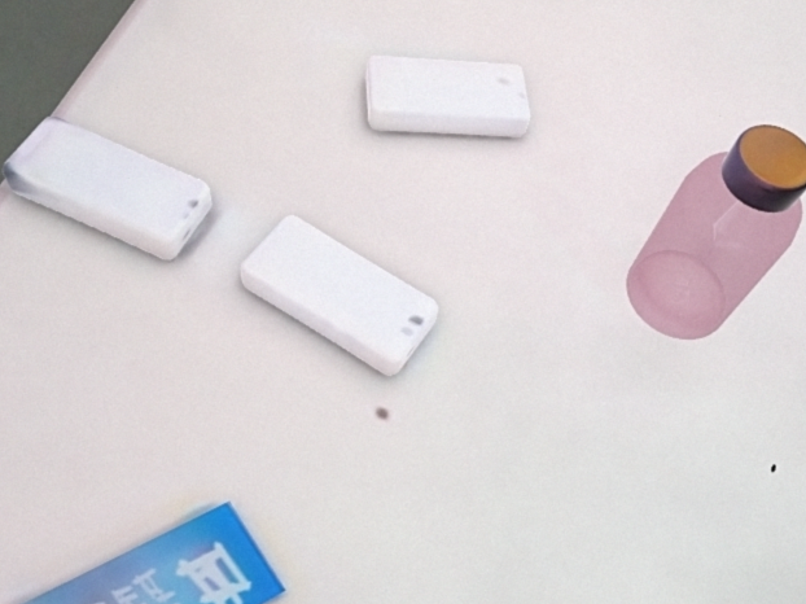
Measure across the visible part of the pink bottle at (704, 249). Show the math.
Physical span ≈ 9.2 cm
Endpoints: (659, 220), (757, 283)
Apparent span = √((757 - 659)² + (283 - 220)²) = 117 px
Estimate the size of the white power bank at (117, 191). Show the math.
Physical span ≈ 15.3 cm
Endpoints: (19, 147), (196, 226)
Apparent span = √((196 - 19)² + (226 - 147)²) = 194 px
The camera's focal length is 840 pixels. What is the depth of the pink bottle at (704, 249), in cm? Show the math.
Distance from the camera = focal length · physical span / apparent span = 840 · 9.2 / 117 = 66.1 cm
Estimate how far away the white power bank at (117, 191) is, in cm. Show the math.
Distance from the camera = focal length · physical span / apparent span = 840 · 15.3 / 194 = 66.2 cm
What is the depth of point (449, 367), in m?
0.69
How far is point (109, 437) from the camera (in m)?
0.62
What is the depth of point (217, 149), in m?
0.75
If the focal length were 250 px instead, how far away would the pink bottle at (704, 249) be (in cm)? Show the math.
Distance from the camera = focal length · physical span / apparent span = 250 · 9.2 / 117 = 19.7 cm
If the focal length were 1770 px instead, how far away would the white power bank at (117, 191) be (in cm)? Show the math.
Distance from the camera = focal length · physical span / apparent span = 1770 · 15.3 / 194 = 139.6 cm
